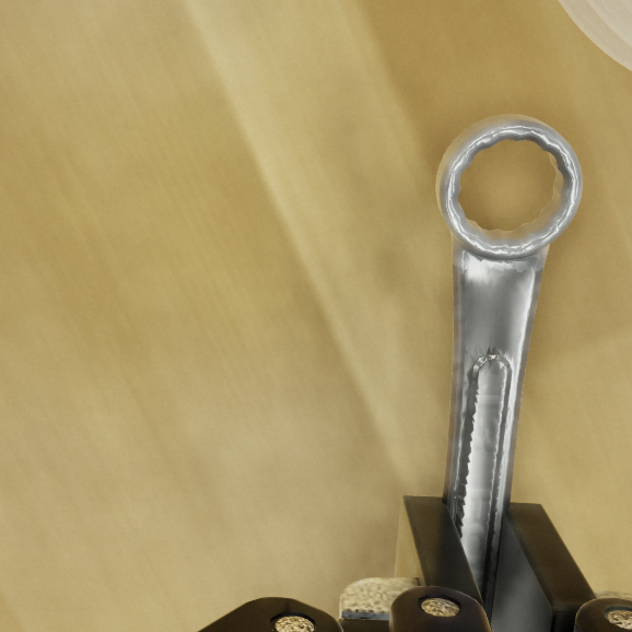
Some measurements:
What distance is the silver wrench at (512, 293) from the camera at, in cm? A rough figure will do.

15 centimetres

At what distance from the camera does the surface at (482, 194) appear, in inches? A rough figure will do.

7 inches

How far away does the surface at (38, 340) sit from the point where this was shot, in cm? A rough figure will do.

18 centimetres

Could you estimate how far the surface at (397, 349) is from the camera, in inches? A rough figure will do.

7 inches

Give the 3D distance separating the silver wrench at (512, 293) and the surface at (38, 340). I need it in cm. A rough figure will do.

9 centimetres

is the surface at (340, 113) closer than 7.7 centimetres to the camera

No

